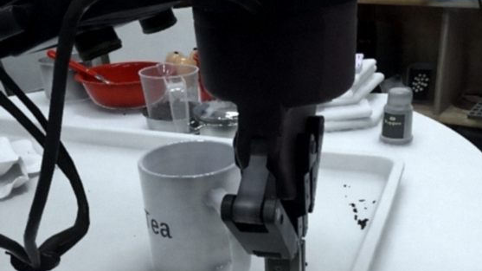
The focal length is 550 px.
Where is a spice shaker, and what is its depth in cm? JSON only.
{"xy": [389, 132], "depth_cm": 72.3}
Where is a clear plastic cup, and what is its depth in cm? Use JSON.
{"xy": [158, 83], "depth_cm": 73.9}
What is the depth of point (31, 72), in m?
1.636
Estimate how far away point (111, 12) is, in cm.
21.9
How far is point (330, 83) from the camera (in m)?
0.240
